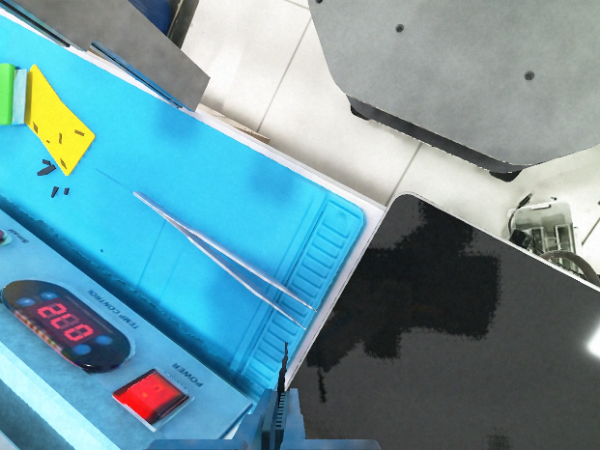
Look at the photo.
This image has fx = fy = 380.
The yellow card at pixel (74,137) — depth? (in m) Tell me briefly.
Approximately 0.256 metres.
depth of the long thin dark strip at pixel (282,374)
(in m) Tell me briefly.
Maybe 0.177 metres.
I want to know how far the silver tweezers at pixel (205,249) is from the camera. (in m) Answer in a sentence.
It's 0.223 metres away.
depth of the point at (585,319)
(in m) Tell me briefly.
Estimated at 0.166 metres.
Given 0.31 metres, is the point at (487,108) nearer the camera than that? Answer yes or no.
no
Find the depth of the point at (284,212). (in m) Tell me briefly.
About 0.214 metres.
